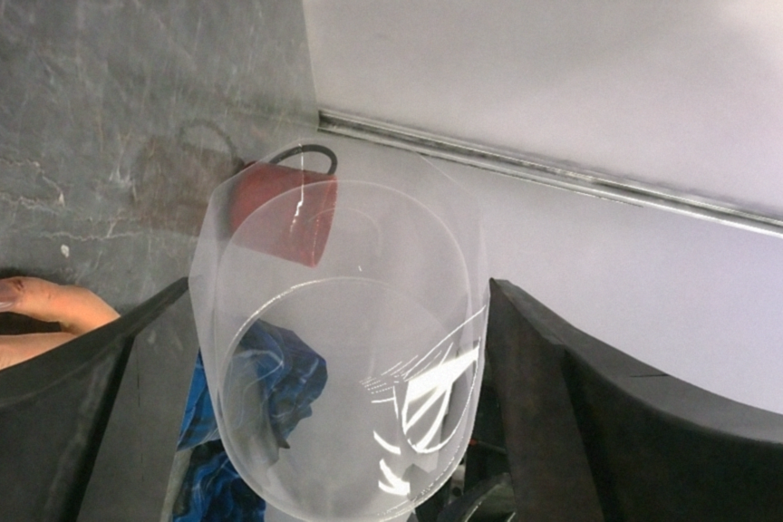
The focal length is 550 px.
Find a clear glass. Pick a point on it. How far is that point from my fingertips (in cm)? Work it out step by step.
Where the fingertips would meet: at (343, 275), depth ≈ 14.4 cm
Clear glass: at (379, 279), depth ≈ 11.2 cm
Forward = object depth - fingertip depth = 11.2 - 14.4 = -3.2 cm
Right of the fingertips ≈ 0.7 cm
Down from the fingertips ≈ 0.0 cm
Distance = √(forward² + right² + down²) = √((-3.2)² + 0.7² + 0.0²) = 3.3 cm
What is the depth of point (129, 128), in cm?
30.3
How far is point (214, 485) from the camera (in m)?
0.648
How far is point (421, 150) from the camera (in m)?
0.833
